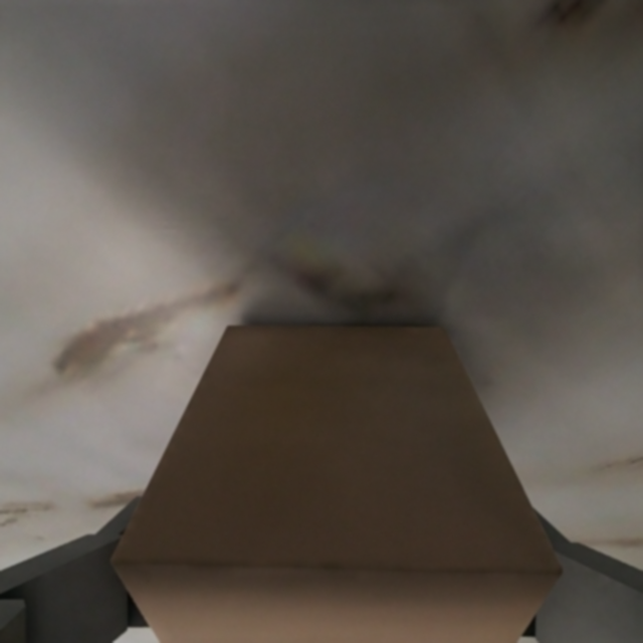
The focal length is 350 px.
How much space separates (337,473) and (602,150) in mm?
87

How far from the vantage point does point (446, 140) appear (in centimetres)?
7.6

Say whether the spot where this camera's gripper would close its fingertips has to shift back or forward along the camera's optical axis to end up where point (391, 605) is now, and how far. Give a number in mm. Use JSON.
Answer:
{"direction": "back", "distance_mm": 34}

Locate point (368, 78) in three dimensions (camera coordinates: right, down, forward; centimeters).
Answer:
(0.9, -4.9, 7.1)

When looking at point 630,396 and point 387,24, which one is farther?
point 630,396

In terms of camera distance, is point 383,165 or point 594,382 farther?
point 594,382

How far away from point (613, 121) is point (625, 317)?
0.05 meters

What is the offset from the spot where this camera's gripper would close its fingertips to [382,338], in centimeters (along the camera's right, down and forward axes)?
(1.4, -4.4, 0.7)

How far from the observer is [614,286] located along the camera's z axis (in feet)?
0.30

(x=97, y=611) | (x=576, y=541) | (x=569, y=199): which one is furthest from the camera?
(x=576, y=541)

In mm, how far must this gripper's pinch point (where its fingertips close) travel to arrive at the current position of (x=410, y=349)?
47

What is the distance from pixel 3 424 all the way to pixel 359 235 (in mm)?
142

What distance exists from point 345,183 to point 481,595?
0.08m

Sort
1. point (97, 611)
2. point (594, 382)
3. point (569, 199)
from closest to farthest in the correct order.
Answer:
point (97, 611), point (569, 199), point (594, 382)

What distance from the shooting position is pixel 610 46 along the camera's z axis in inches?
2.65

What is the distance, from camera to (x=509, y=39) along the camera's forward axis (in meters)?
0.07

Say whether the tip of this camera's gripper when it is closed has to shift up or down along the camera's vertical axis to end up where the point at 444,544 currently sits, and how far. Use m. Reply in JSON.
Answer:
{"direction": "up", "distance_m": 0.019}

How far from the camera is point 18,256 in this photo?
0.09m

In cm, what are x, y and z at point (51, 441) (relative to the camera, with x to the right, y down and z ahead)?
(-10.0, 4.4, 13.0)

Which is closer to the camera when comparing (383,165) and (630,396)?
(383,165)

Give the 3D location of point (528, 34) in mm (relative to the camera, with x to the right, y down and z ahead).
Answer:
(39, -54, 67)

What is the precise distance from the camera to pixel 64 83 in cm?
7.3

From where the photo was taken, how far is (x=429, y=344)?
89 millimetres

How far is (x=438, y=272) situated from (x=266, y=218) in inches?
1.81

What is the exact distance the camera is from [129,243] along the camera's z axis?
0.09 metres

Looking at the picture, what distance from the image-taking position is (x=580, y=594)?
58 millimetres

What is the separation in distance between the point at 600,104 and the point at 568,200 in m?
0.02
